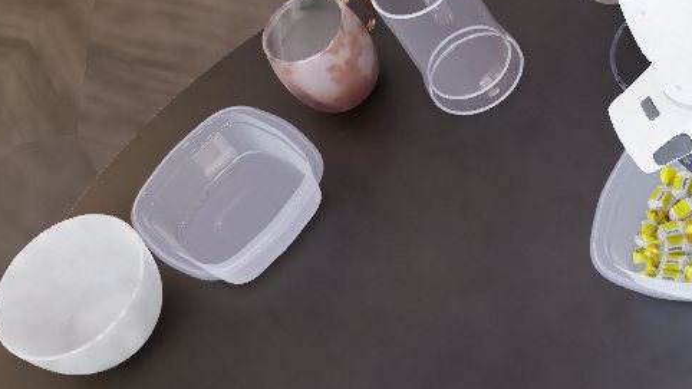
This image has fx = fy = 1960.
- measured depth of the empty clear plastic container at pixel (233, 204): 1.92 meters
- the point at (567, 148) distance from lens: 1.78 meters
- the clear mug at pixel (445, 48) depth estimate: 1.78 meters
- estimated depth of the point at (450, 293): 1.75 meters
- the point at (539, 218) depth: 1.75 meters
